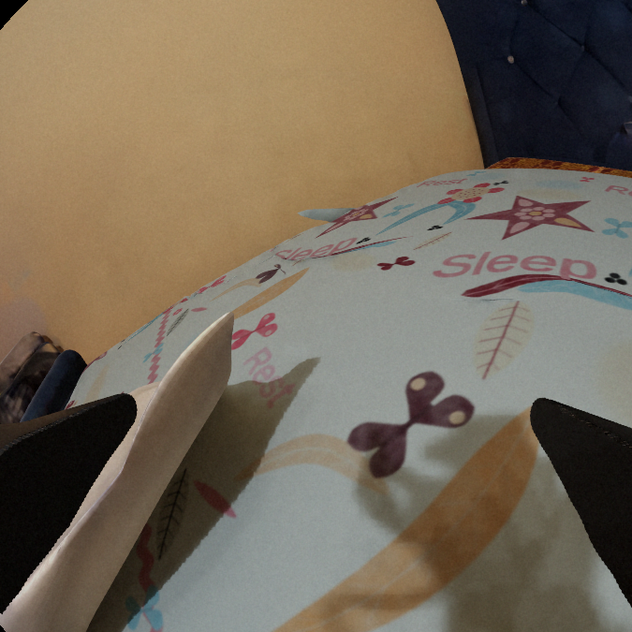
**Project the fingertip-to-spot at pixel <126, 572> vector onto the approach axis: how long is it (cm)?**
6.1

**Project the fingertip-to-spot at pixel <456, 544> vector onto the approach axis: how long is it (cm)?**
5.9

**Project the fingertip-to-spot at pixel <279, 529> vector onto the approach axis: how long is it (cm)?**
10.3

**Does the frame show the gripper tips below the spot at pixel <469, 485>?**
no

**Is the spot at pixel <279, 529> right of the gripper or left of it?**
left

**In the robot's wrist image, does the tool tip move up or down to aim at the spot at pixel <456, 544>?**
down

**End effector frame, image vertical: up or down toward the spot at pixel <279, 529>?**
down

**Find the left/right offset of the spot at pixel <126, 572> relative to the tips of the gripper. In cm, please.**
23.4 to the left

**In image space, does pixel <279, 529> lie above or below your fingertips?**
below

